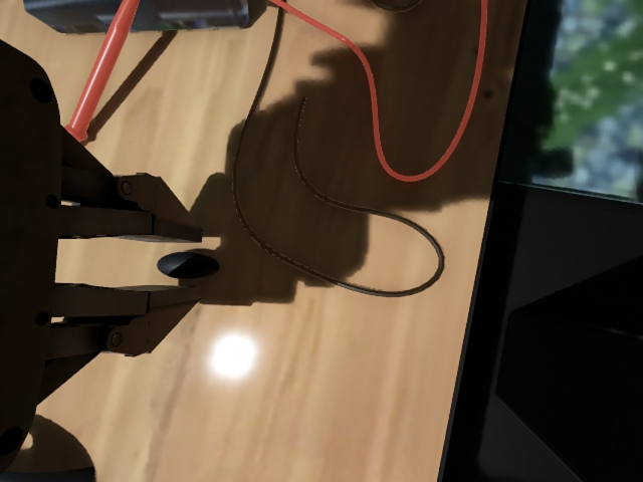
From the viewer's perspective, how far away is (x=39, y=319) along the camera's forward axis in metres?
0.070

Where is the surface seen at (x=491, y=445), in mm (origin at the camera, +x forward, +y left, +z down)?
(538, -268, 322)

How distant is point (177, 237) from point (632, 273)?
671 millimetres

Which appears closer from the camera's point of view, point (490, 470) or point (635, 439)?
point (635, 439)

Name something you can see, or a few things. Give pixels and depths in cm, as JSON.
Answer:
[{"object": "black oval disc", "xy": [170, 264], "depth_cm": 16.5}]

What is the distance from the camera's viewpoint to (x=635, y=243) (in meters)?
0.534

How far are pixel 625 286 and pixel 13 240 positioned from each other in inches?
27.97

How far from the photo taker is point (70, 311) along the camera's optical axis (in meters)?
0.091

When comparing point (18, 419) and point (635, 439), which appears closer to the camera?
point (18, 419)

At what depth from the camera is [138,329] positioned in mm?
118

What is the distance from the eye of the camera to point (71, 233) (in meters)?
0.091

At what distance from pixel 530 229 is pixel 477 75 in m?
0.483

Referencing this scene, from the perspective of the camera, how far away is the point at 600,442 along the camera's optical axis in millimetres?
305

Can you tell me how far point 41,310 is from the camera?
0.070 metres

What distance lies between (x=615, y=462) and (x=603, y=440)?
0.065ft

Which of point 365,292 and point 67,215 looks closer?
point 67,215

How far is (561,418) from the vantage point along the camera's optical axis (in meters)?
0.366

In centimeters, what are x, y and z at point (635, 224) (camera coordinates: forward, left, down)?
(53.7, -49.4, -2.6)
